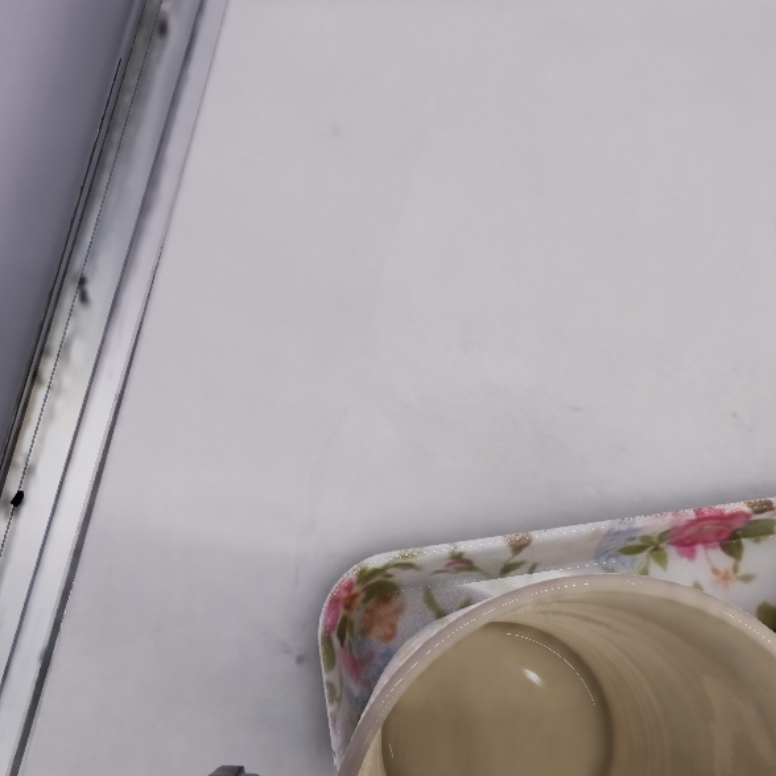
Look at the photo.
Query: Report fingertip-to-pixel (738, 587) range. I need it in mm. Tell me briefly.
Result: 197 mm away.
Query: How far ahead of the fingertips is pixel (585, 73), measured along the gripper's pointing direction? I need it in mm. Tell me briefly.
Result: About 253 mm, forward only.
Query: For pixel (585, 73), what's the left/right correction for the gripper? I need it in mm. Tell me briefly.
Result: 56 mm right to line up with pixel (585, 73).
